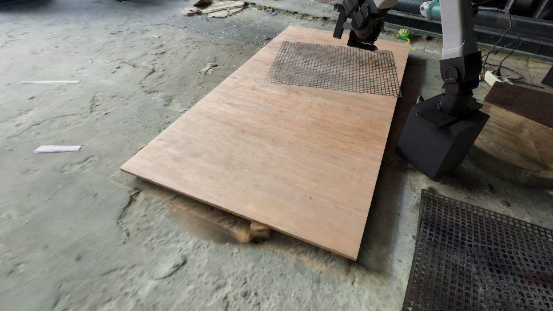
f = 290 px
Q: how far away is the torn scrap located at column 207, row 6 from the camera in this shot
(Unit: millimetres) Number only.
A: 1939
Q: how far away is the black perforated sheet located at column 534, row 300 from the camera in this shot
(Unit: millimetres) Number only.
A: 556
Q: how far away is the small tan block located at column 261, row 232 from the camera in this shot
(Unit: millimetres) Number only.
A: 663
Q: how far away is the plywood board located at column 257, row 150 from the camera in this shot
(Unit: millimetres) Number only.
A: 841
Q: how far away is the dark grey metal beam located at column 552, row 60 from the camera in this shot
(Unit: millimetres) Number only.
A: 1380
Q: how far away is pixel column 222, row 155 from the camera in this shot
(Unit: millimetres) Number only.
A: 824
Q: How far does pixel column 295, row 204 lie from the point of view of this shot? (Unit: millimetres) Number only.
A: 698
Q: Guess how far pixel column 392, row 107 is from the lens. (Unit: millimetres) Number only.
A: 1015
